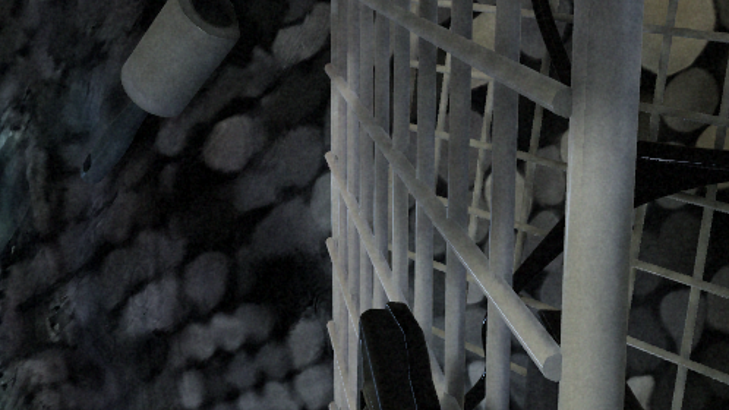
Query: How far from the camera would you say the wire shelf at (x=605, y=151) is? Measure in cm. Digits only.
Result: 11.6
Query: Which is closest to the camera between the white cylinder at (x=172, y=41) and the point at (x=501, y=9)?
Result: point at (x=501, y=9)
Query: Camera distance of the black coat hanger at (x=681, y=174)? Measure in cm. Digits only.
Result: 40.4
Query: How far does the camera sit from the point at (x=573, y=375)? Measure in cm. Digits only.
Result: 12.2
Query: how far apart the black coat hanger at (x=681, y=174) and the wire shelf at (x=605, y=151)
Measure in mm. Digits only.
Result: 299
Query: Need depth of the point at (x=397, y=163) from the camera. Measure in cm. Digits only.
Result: 21.9
